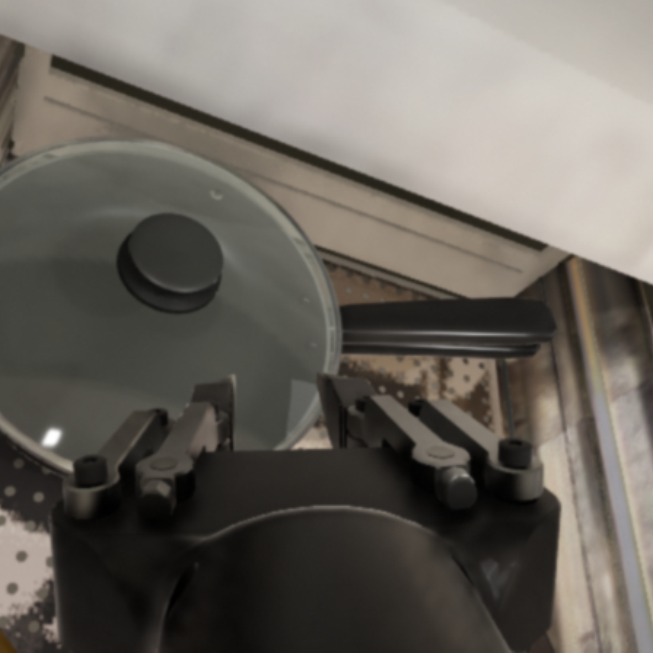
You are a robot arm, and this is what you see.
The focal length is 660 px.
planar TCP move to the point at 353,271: Right 2.9 inches, up 0.0 inches
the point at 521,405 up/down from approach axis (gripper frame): Down 3.6 inches
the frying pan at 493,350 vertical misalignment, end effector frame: Down 1.6 inches
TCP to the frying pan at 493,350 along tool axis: 7.6 inches
